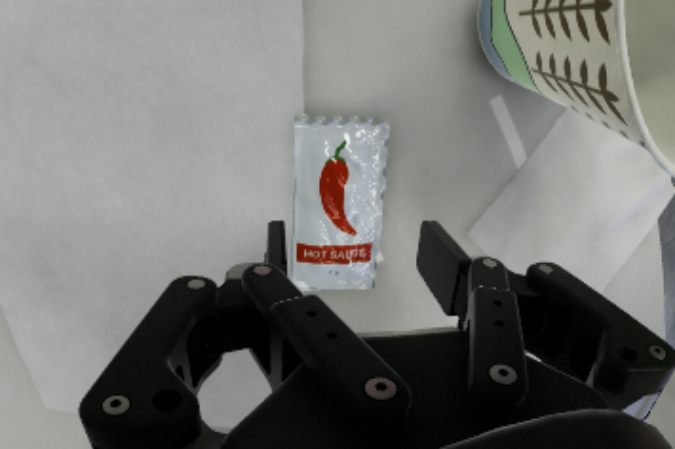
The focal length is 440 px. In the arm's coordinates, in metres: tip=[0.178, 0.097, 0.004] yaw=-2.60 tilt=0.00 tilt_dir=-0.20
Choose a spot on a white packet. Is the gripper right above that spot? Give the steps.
White packet: at (339, 191)
Where the gripper would land: (340, 211)
Error right in the picture ≈ -0.001 m
Error up in the picture ≈ 0.010 m
Picture right, in the arm's axes = (cos(yaw), sin(yaw)) = (cos(-2.60), sin(-2.60)) = (-0.857, -0.516)
Picture up, in the arm's axes = (-sin(yaw), cos(yaw)) = (0.516, -0.857)
Move = error right × picture right + error up × picture up = -0.001 × (-0.857, -0.516) + 0.010 × (0.516, -0.857) = (0.006, -0.008) m
Target = tip + move = (0.178, 0.097) + (0.006, -0.008) = (0.184, 0.089) m
Distance to move = √(0.006² + (-0.008)²) = 0.010 m
Lined up (within 0.02 m)? 0.010 < 0.02, so yes
